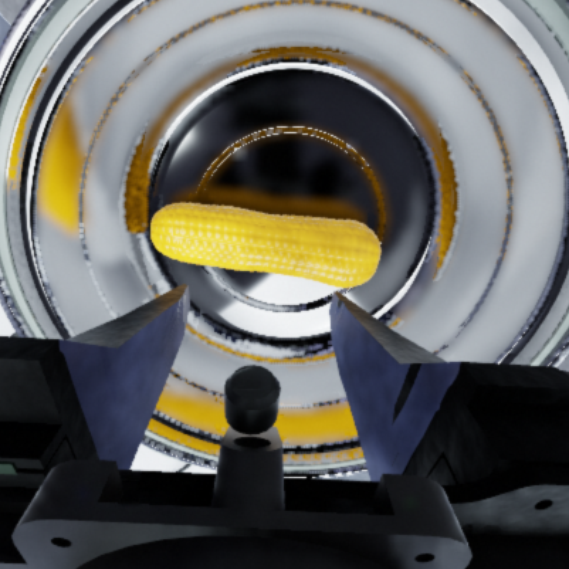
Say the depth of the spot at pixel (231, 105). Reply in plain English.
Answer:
It's roughly 16.6 cm from the lens.
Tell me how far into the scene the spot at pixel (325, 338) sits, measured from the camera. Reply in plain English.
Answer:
24.2 cm, roughly.
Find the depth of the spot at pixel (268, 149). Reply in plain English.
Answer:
Approximately 18.0 cm.
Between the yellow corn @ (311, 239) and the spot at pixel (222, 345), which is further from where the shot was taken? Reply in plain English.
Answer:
I'd go with the spot at pixel (222, 345).
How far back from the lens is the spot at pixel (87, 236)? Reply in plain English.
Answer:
It's about 15.1 cm away.
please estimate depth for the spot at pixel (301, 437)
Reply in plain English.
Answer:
I'd estimate 19.3 cm.
